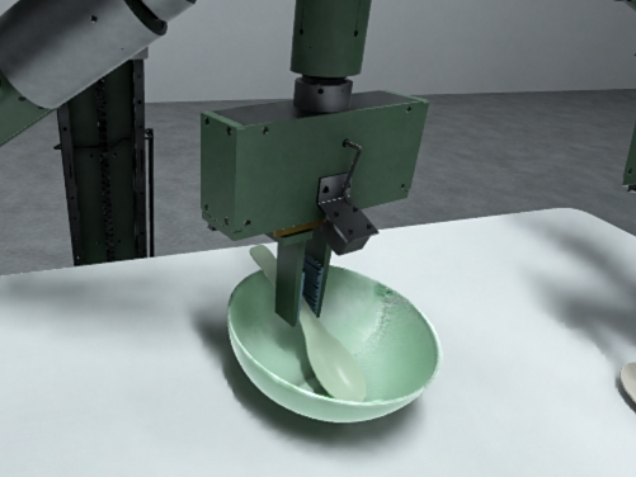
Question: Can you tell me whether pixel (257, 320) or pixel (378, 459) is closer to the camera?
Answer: pixel (378, 459)

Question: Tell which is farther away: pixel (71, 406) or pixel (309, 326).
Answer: pixel (309, 326)

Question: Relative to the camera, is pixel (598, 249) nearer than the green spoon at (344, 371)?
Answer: nope

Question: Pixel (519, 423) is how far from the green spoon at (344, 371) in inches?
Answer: 5.5

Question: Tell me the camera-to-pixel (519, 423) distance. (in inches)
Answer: 16.9

